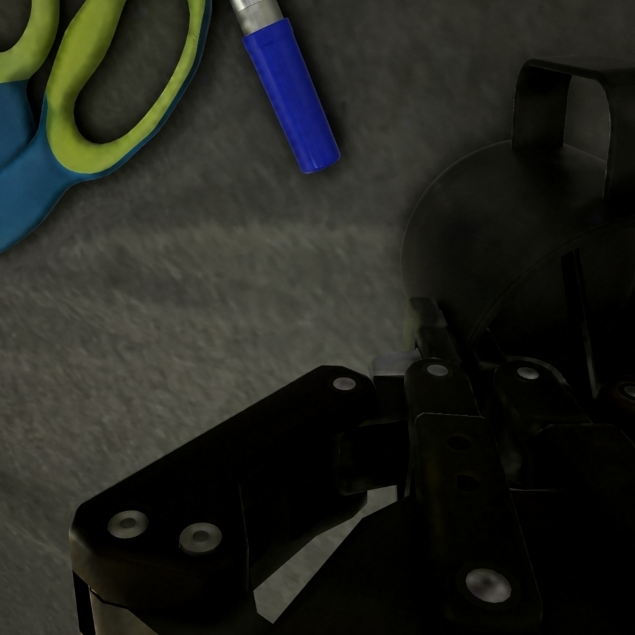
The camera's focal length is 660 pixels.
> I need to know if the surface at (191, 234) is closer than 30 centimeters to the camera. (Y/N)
Y
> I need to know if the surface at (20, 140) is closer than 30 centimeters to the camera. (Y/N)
Y
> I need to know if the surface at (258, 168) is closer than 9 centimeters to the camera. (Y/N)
N
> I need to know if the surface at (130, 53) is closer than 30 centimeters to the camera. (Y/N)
Y
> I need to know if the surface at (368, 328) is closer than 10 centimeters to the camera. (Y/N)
N
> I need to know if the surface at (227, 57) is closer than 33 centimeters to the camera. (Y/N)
Y
